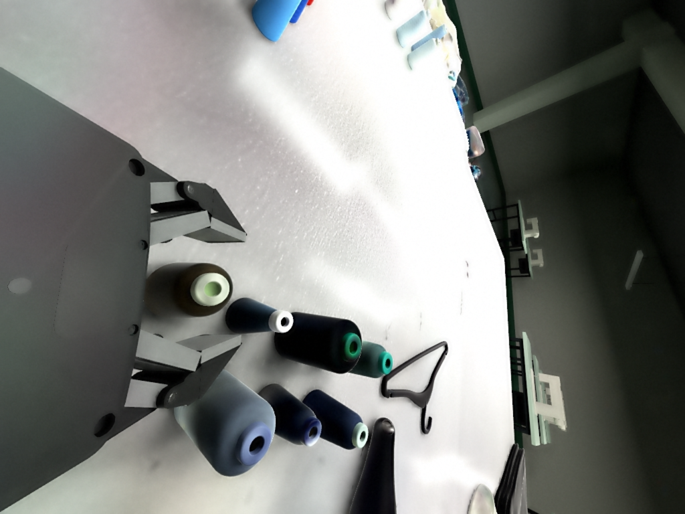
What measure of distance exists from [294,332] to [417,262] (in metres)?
0.481

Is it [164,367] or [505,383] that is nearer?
[164,367]

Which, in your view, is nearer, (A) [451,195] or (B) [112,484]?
(B) [112,484]

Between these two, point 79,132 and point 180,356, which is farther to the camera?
point 180,356

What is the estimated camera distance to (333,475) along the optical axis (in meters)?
0.345

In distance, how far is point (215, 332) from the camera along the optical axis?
0.807ft

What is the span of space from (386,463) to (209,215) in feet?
1.551

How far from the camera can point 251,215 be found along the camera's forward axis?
0.959 ft

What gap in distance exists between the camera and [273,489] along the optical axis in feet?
0.901

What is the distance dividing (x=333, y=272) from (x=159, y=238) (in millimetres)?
314

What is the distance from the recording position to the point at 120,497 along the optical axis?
182mm

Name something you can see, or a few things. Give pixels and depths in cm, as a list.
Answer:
- black tapered cylinder [330, 346]: 23.1 cm

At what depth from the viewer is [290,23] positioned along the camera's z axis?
15.02 inches

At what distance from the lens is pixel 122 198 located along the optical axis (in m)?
0.060

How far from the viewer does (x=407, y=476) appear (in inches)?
19.49

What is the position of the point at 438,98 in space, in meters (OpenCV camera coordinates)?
(0.441, -0.726, 1.016)

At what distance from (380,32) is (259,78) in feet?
1.807

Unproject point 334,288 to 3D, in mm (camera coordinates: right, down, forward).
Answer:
(-15, 56, 390)
